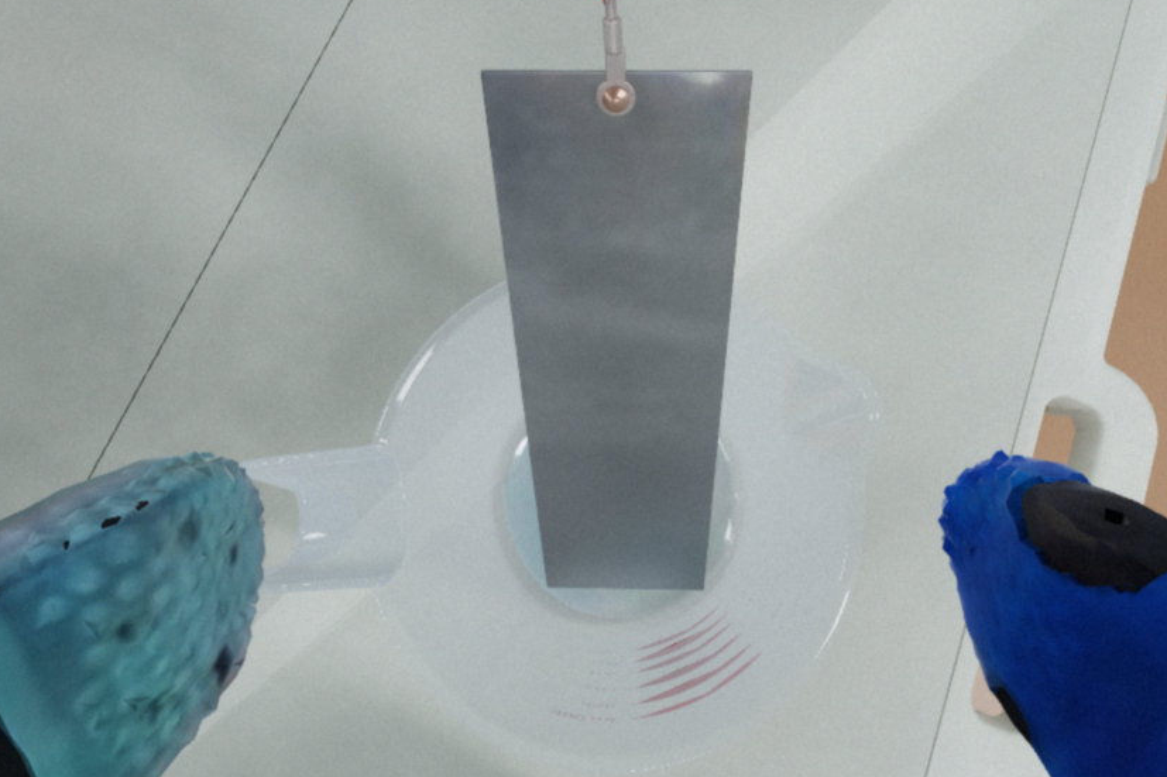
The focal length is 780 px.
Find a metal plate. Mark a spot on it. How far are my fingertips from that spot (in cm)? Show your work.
Where the fingertips would meet: pixel (607, 445), depth ≈ 8.7 cm
Metal plate: pixel (630, 229), depth ≈ 14.3 cm
Ahead = object depth − fingertip depth = 14.3 − 8.7 = 5.6 cm
Right of the fingertips ≈ 0.3 cm
Down from the fingertips ≈ -2.9 cm
Total distance = √(ahead² + right² + down²) = √(5.6² + 0.3² + (-2.9)²) = 6.3 cm
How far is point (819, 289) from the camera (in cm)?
24.4
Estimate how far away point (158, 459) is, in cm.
7.1
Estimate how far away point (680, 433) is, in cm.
17.7
